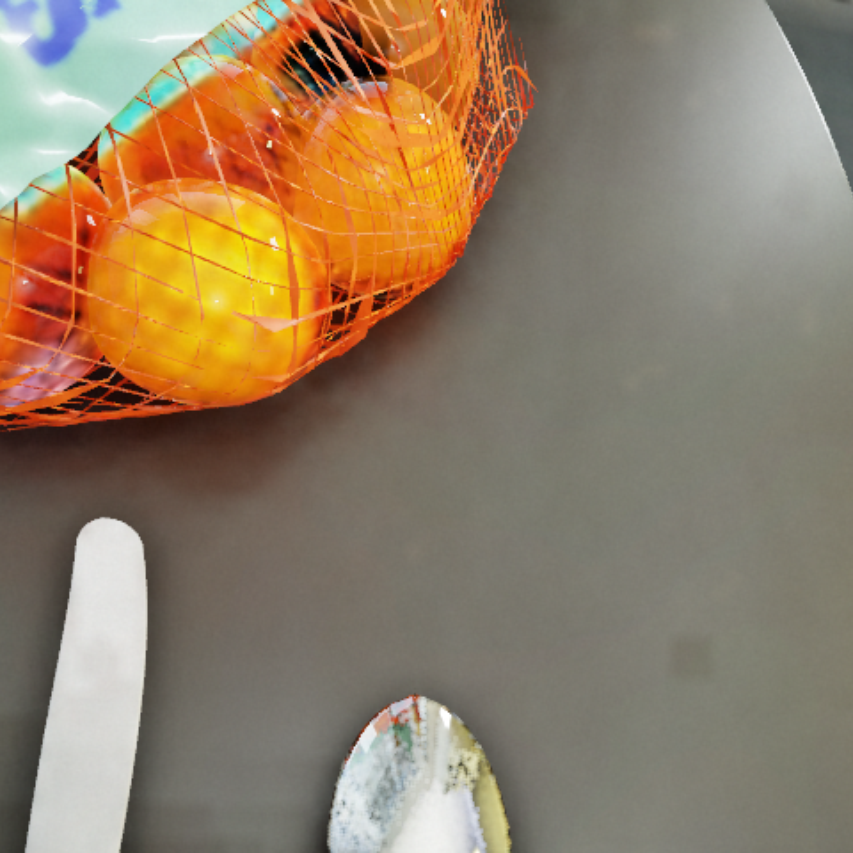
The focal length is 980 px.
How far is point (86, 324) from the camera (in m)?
0.20
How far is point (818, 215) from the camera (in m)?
0.32
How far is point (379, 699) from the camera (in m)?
0.20
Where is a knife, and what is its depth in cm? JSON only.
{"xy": [100, 770], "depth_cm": 18.1}
